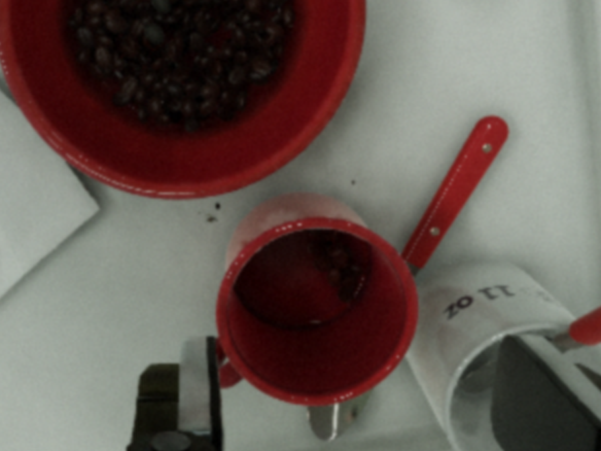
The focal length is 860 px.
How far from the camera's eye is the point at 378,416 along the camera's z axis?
19.65 inches

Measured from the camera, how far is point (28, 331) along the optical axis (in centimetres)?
46.6

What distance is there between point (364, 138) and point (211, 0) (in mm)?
107

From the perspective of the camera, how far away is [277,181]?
0.457 m

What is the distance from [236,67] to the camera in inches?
16.66

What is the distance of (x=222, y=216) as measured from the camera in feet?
1.506

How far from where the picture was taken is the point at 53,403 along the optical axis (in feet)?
1.571

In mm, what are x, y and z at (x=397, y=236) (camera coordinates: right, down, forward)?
(51, 6, 471)

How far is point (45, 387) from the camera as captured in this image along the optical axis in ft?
1.561

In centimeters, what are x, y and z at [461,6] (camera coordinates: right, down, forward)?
(7.9, -10.8, 44.2)

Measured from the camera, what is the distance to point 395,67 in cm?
44.7
